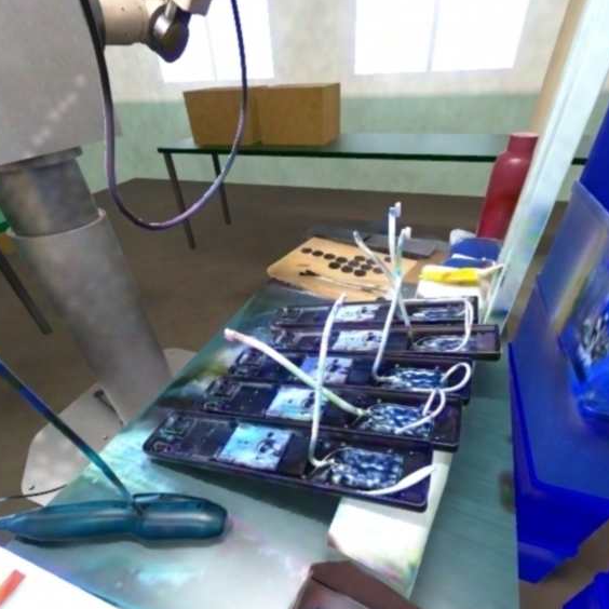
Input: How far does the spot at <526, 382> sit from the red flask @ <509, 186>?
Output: They're about 467 millimetres apart.
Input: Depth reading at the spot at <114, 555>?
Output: I'd estimate 358 millimetres.
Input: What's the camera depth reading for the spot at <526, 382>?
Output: 830 millimetres.
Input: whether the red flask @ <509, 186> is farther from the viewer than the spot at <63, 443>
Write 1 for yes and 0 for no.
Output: 0
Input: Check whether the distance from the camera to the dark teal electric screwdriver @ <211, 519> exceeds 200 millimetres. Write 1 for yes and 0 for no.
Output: 1
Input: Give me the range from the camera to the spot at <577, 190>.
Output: Maybe 756 millimetres.
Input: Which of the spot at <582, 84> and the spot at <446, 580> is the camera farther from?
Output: The more distant is the spot at <582, 84>.
